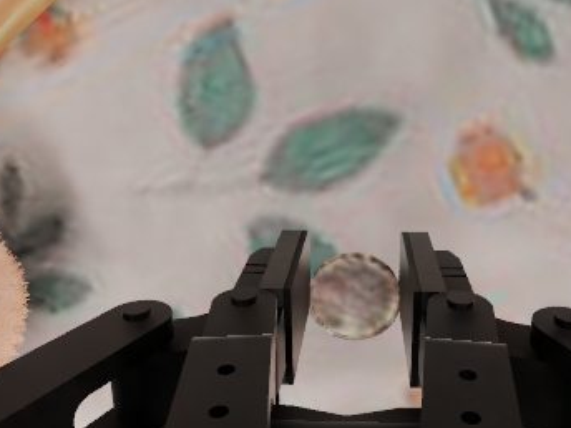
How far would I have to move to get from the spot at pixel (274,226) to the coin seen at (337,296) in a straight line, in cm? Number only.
5.4
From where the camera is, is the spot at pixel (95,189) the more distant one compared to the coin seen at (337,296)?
Yes.
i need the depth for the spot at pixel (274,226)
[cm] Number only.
20.8
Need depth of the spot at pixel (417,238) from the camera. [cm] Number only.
14.5
